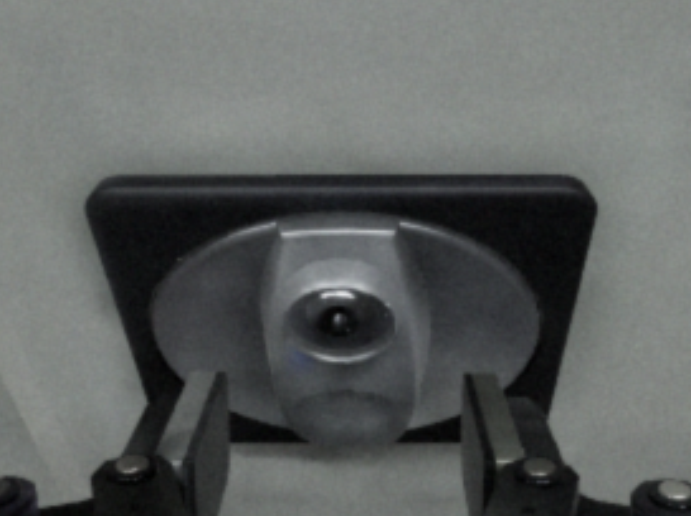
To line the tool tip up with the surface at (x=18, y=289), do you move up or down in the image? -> Up
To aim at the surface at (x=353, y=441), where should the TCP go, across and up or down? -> Right: 0.1 cm / down: 1.3 cm
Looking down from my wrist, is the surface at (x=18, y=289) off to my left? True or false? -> True
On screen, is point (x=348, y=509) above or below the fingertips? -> Below
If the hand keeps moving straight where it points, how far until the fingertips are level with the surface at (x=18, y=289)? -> 0.6 cm
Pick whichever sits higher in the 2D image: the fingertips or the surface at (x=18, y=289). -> The surface at (x=18, y=289)
